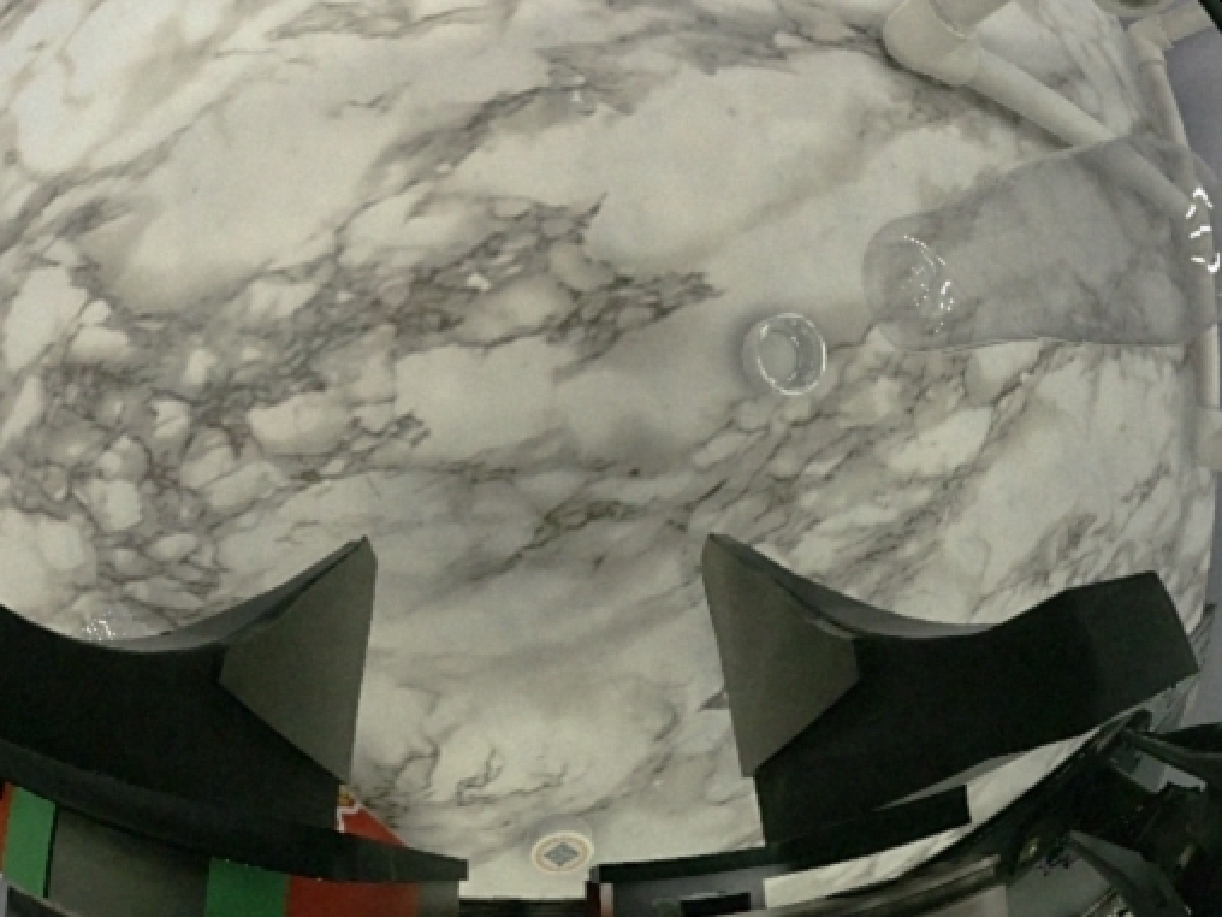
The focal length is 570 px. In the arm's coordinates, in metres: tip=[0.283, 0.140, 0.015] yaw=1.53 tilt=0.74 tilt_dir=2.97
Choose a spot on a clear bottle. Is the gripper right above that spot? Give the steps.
Clear bottle: at (1105, 217)
Where the gripper would land: (522, 491)
Error right in the image ≈ 0.142 m
Error up in the image ≈ 0.082 m
Image right, in the arm's axes = (cos(yaw), sin(yaw)) = (cos(1.53), sin(1.53)) = (0.041, 0.999)
Image up, in the arm's axes = (-sin(yaw), cos(yaw)) = (-0.999, 0.041)
Move = error right × image right + error up × image up = 0.142 × (0.041, 0.999) + 0.082 × (-0.999, 0.041) = (-0.076, 0.145) m
Target = tip + move = (0.283, 0.140) + (-0.076, 0.145) = (0.207, 0.285) m
Distance to move = √((-0.076)² + 0.145²) = 0.164 m
Lined up (within 0.02 m)? 0.164 ≥ 0.02, so no
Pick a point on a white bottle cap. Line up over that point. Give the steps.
White bottle cap: at (773, 355)
Where the gripper would land: (522, 491)
Error right in the image ≈ 0.099 m
Error up in the image ≈ 0.049 m
Image right, in the arm's axes = (cos(yaw), sin(yaw)) = (cos(1.53), sin(1.53)) = (0.041, 0.999)
Image up, in the arm's axes = (-sin(yaw), cos(yaw)) = (-0.999, 0.041)
Move = error right × image right + error up × image up = 0.099 × (0.041, 0.999) + 0.049 × (-0.999, 0.041) = (-0.045, 0.101) m
Target = tip + move = (0.283, 0.140) + (-0.045, 0.101) = (0.238, 0.241) m
Distance to move = √((-0.045)² + 0.101²) = 0.111 m
Already lined up (within 0.02 m)? 0.111 ≥ 0.02, so no
